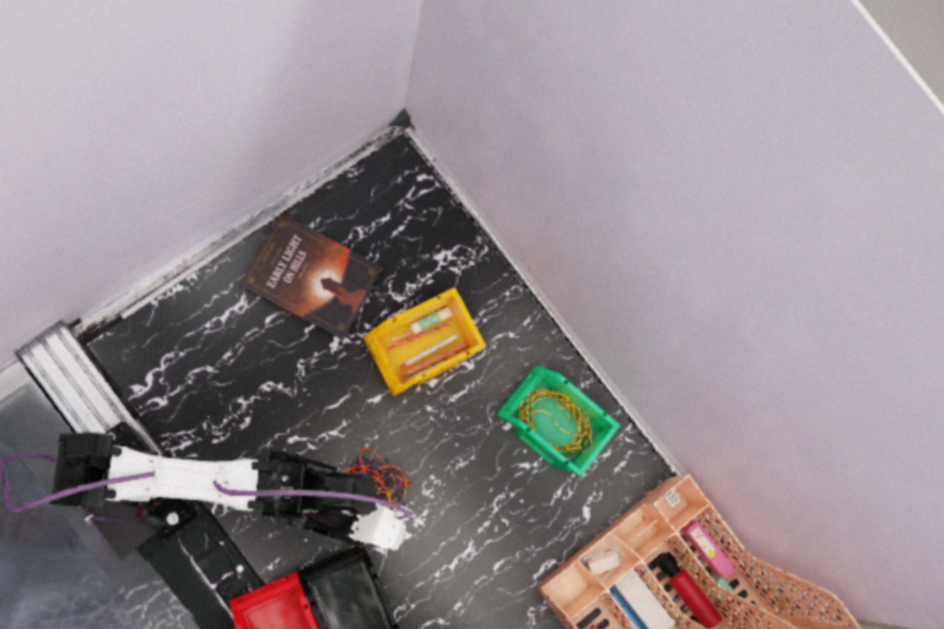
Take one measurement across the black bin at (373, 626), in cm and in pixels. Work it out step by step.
Physical size: about 11.8 cm
Edge pixels: (317, 623), (385, 595)
Size in pixels = sqrt((385 - 317)^2 + (623 - 595)^2) = 74 px
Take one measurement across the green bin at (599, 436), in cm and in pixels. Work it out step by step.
Physical size: about 18.7 cm
Edge pixels: (517, 387), (598, 454)
Size in pixels = sqrt((598 - 517)^2 + (454 - 387)^2) = 105 px
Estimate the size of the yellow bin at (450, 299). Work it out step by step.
Physical size: about 18.6 cm
Edge pixels: (377, 365), (471, 318)
Size in pixels = sqrt((471 - 377)^2 + (365 - 318)^2) = 105 px
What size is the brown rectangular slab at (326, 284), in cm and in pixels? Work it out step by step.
Physical size: about 20.9 cm
Edge pixels: (260, 249), (363, 304)
Size in pixels = sqrt((363 - 260)^2 + (304 - 249)^2) = 117 px
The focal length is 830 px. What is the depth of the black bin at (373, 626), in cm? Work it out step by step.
Distance = focal length * physical size / size in pixels = 830 * 11.8 / 74 = 132.4 cm
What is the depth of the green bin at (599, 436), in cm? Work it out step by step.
Distance = focal length * physical size / size in pixels = 830 * 18.7 / 105 = 147.8 cm
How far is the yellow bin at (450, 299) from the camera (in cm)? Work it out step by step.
Distance = focal length * physical size / size in pixels = 830 * 18.6 / 105 = 147.0 cm
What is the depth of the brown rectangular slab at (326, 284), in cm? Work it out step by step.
Distance = focal length * physical size / size in pixels = 830 * 20.9 / 117 = 148.3 cm
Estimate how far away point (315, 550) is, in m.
1.458
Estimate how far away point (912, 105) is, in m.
0.683
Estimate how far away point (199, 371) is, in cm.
147.2
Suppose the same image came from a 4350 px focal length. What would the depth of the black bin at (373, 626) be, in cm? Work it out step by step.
Distance = focal length * physical size / size in pixels = 4350 * 11.8 / 74 = 693.6 cm
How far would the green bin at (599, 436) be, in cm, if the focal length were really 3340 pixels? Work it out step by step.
Distance = focal length * physical size / size in pixels = 3340 * 18.7 / 105 = 594.8 cm
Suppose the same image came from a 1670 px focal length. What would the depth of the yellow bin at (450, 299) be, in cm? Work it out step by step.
Distance = focal length * physical size / size in pixels = 1670 * 18.6 / 105 = 295.8 cm
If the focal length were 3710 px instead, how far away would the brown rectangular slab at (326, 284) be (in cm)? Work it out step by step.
Distance = focal length * physical size / size in pixels = 3710 * 20.9 / 117 = 662.7 cm
